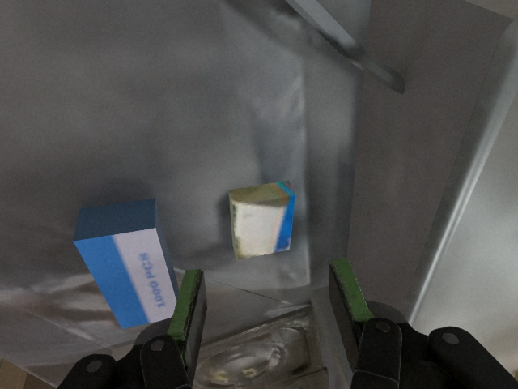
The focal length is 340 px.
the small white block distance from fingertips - 1.7 in.
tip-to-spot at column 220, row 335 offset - Left 1.4 in, down 5.3 in and forward 3.8 in.
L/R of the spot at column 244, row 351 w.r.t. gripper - Left.
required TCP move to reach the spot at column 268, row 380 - Right 0.4 in, down 10.1 in and forward 5.8 in.
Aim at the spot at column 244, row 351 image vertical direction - Down.
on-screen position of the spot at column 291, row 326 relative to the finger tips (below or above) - Below.
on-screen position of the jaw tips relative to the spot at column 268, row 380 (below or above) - Above.
